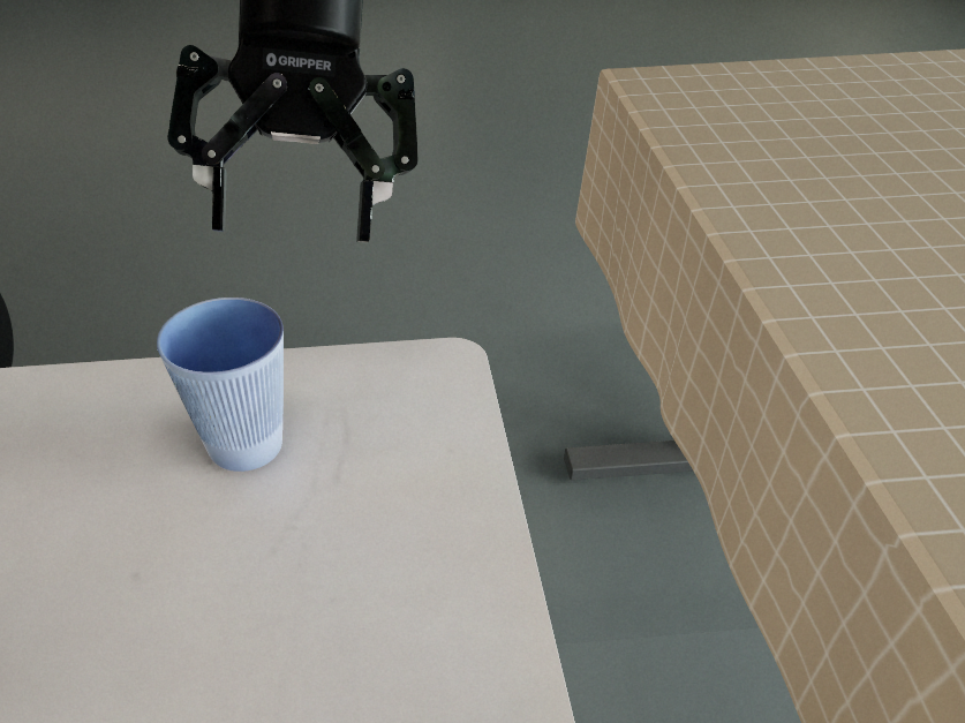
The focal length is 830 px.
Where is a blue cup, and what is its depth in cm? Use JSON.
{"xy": [223, 392], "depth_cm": 53.4}
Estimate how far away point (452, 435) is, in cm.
62.5
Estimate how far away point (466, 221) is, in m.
2.27
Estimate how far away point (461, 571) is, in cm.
53.6
